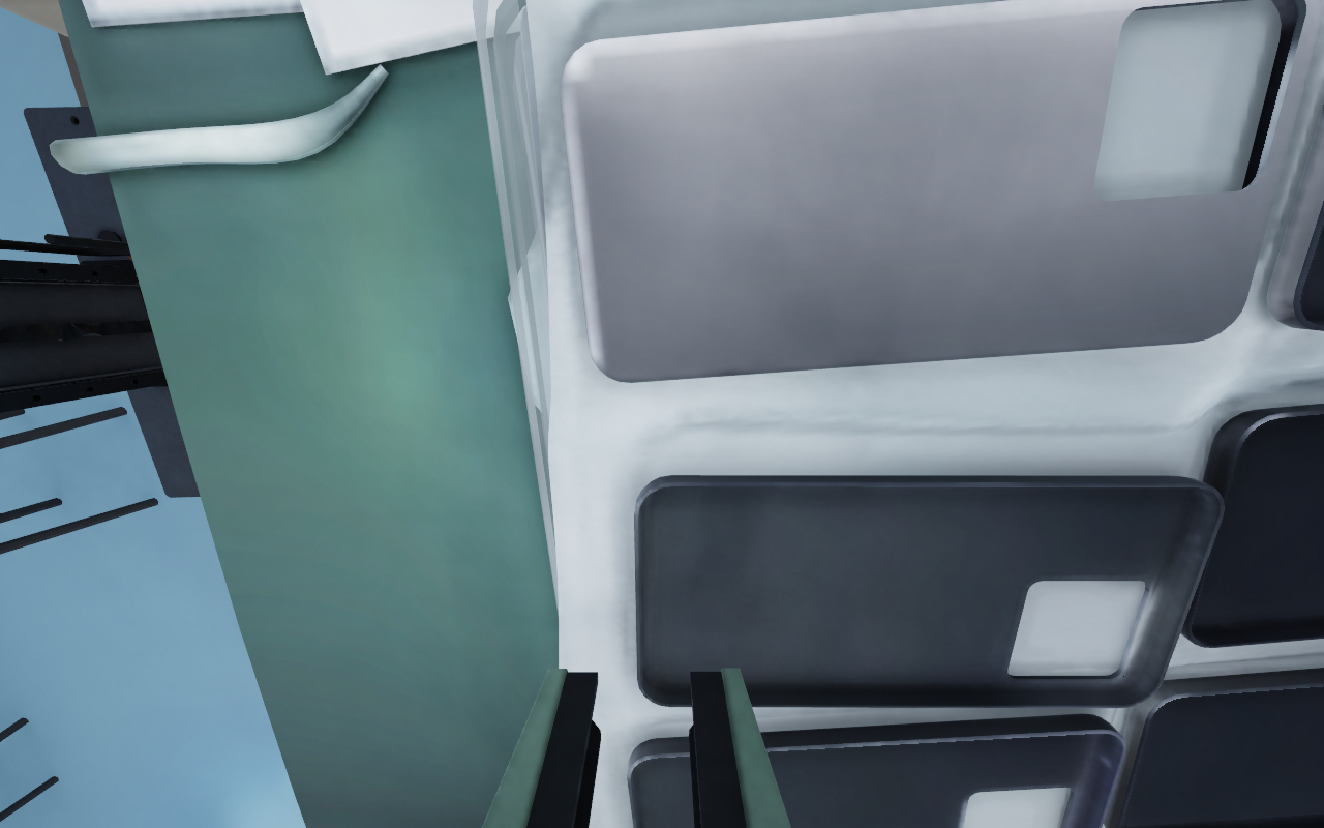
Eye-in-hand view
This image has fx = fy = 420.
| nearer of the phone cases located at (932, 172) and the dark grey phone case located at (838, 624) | the phone cases |
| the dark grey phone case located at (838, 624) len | 17 cm |
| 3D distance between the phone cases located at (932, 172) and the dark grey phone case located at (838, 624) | 13 cm |
